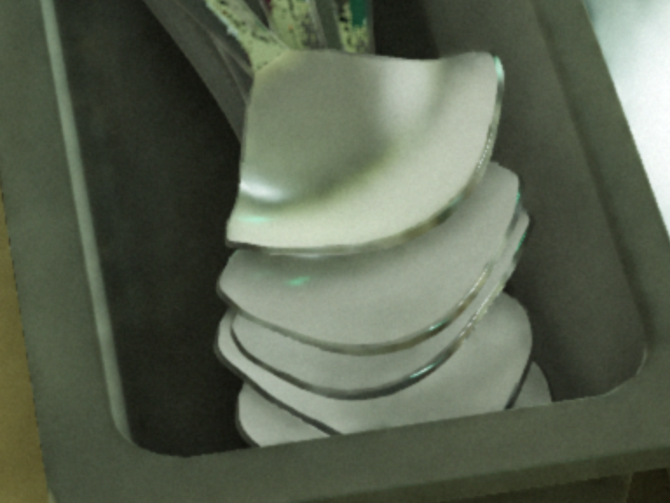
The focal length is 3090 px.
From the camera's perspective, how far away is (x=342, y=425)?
35.2 centimetres

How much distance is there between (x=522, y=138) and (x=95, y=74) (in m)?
0.074

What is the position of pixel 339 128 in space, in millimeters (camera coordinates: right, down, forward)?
(1, -15, 370)

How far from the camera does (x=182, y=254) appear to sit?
0.407m

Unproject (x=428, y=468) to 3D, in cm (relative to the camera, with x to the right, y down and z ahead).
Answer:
(1.0, 2.3, 32.3)

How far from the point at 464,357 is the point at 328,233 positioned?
1.18 inches

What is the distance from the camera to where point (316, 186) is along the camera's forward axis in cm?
36.7

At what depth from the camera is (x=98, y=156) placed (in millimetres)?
420

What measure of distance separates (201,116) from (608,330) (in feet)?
0.305

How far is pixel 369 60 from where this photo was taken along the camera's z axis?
1.220ft

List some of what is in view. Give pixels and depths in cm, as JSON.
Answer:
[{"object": "teaspoon", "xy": [307, 110], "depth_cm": 37.2}]

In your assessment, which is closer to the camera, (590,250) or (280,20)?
(590,250)

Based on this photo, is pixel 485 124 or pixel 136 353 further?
pixel 136 353

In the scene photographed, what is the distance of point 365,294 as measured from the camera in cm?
35.5

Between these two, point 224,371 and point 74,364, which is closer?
point 74,364

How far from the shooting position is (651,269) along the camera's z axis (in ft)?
1.124

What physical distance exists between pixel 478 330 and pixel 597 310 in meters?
0.022

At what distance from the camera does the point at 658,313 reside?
0.338 meters
